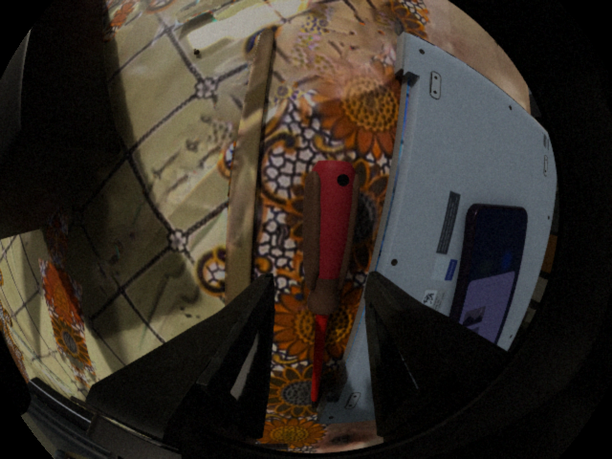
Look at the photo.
left or right for the long flat strip @ (239, 245)
[a] left [b] right
[a] left
Estimate the straight-line distance from the gripper tips to point (325, 77).
[a] 22.8cm [b] 12.2cm
[b] 12.2cm
How far must the end effector travel sideways and vertically to aim directly at the red screwdriver @ (330, 185)?
[a] 0.5cm right / 3.3cm up [b] 0.5cm right / 3.3cm down
[a] 0.5cm right / 3.3cm up
